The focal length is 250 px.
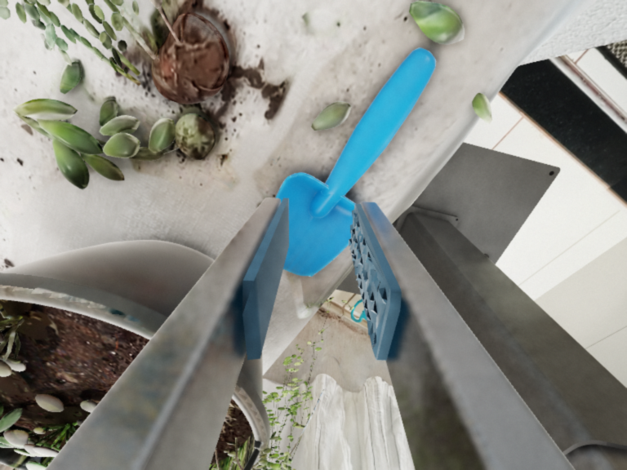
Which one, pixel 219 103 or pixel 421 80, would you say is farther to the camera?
pixel 219 103

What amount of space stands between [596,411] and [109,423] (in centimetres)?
43.1

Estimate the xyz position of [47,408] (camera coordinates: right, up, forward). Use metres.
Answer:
(-0.205, -0.134, 0.191)

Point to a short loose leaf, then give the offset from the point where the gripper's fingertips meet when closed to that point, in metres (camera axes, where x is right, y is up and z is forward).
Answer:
[481, 99], offset (0.109, 0.086, 0.069)

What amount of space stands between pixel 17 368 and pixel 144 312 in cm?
10.6

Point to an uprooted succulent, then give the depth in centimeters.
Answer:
(206, 63), 14.6 centimeters

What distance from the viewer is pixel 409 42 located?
0.154 metres

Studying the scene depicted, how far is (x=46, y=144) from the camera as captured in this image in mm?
199

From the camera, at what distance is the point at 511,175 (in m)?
0.687

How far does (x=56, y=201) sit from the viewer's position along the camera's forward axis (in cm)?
22.1

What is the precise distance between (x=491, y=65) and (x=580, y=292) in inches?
64.22

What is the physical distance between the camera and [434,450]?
0.030 metres

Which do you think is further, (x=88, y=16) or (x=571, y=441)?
(x=571, y=441)

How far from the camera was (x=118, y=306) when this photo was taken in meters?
0.121

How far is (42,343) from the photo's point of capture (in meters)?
0.168

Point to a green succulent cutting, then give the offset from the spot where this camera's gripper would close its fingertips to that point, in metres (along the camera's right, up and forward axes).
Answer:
[193,126], offset (-0.089, 0.074, 0.082)

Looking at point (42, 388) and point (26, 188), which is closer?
point (42, 388)

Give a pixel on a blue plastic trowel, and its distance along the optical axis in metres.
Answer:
(323, 221), 0.214 metres

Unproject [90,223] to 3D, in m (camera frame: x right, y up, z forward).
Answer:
(-0.208, 0.011, 0.230)

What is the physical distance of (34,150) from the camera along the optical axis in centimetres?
20.1

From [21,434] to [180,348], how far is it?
28.4cm

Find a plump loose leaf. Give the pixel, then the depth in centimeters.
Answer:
(442, 29), 14.6 centimeters
